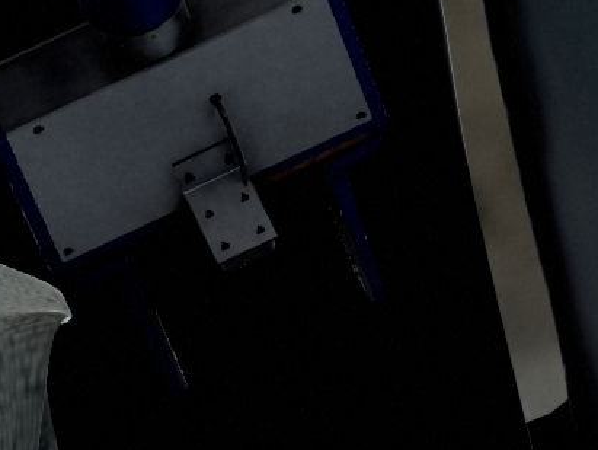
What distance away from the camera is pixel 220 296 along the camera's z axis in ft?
8.711

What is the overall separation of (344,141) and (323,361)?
0.280 meters

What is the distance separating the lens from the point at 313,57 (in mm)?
2346

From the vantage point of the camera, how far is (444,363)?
8.647 ft

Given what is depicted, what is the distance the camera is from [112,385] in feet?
8.692

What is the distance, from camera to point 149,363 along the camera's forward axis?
265.1 cm

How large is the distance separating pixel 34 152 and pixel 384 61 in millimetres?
379

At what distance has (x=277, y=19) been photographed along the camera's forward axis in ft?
7.633

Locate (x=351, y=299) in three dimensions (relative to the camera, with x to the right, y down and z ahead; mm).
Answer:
(24, 34, 2647)

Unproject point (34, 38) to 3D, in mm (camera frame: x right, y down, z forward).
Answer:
(-125, -88, 2696)

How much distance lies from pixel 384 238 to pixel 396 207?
0.050 ft

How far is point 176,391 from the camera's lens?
244.9 centimetres

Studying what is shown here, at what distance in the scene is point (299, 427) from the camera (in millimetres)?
2638

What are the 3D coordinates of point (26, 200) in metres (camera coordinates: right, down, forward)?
(-0.111, -0.010, 2.342)

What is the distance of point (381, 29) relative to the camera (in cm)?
267.8
